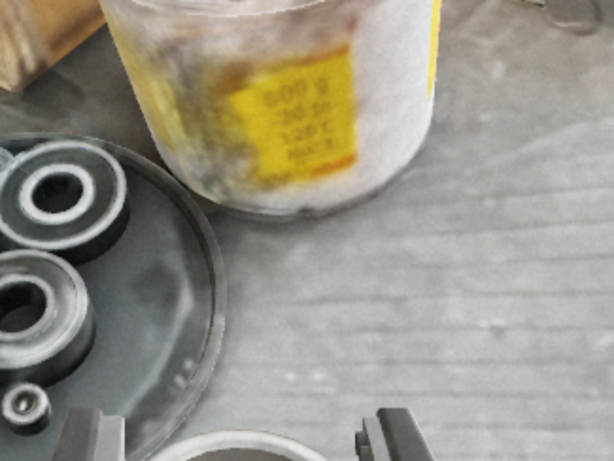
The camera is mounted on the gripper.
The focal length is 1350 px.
Prompt: i need the depth for the point at column 87, row 159
Response: 396 millimeters.

Prompt: i need the depth for the point at column 318, row 87
Response: 357 millimeters.

Prompt: i need the depth for the point at column 278, row 153
Response: 376 millimeters.

Prompt: i need the depth for the point at column 199, row 359
Response: 366 millimeters.

Prompt: i need the depth for the point at column 342, row 199
Response: 399 millimeters.

Prompt: i need the depth for the point at column 486, row 358
Response: 374 millimeters.

Prompt: Give the depth of the point at column 38, row 390 relative to the camera.
Response: 352 millimeters.

